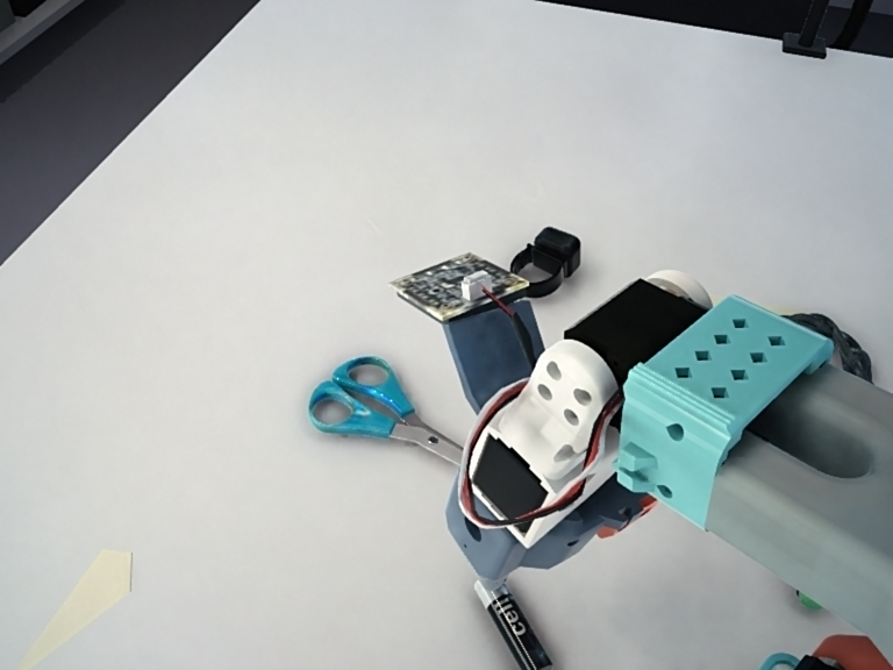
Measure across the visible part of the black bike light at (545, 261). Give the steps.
Actual size: about 3.4 cm
Edge pixels: (527, 243), (563, 279)
Size in the image = sqrt((563 - 527)^2 + (279 - 243)^2) = 51 px
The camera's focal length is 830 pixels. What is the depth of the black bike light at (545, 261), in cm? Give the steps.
Depth = focal length * actual size / size in the image = 830 * 3.4 / 51 = 55.3 cm
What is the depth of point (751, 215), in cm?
61.5
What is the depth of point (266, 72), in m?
0.728
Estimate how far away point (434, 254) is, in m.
0.574
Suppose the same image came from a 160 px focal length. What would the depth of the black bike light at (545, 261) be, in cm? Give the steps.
Depth = focal length * actual size / size in the image = 160 * 3.4 / 51 = 10.7 cm
